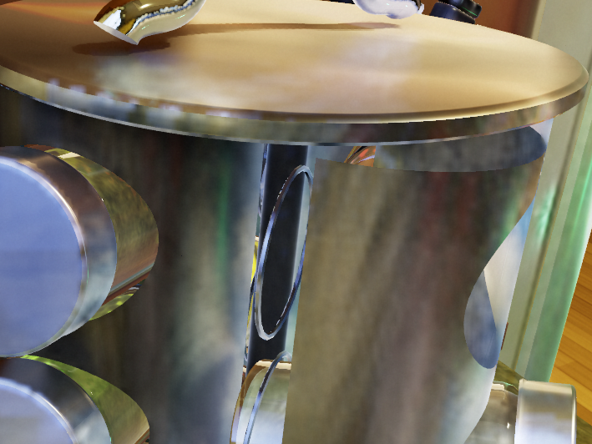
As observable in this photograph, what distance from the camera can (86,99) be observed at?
0.171 meters

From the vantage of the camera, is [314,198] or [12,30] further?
[12,30]

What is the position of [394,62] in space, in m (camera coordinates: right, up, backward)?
(0.024, 0.040, -0.213)

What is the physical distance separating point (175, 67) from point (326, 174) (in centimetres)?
4.6

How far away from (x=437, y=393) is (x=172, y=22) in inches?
4.17

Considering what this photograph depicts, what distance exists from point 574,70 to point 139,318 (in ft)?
0.410

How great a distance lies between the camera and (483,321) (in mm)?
232

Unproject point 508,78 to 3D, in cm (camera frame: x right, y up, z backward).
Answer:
(5.0, 3.4, -20.3)

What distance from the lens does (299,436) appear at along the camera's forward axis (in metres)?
0.198

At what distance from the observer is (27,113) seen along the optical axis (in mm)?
191

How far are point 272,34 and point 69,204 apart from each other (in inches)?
3.60

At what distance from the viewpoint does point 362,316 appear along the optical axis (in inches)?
7.23

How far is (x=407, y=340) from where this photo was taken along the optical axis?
18.7 cm

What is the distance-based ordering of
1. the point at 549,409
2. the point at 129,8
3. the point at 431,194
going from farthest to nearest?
the point at 549,409 → the point at 129,8 → the point at 431,194

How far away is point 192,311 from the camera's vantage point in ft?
0.717

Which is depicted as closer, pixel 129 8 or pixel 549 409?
pixel 129 8

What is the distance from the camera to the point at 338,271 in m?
0.180
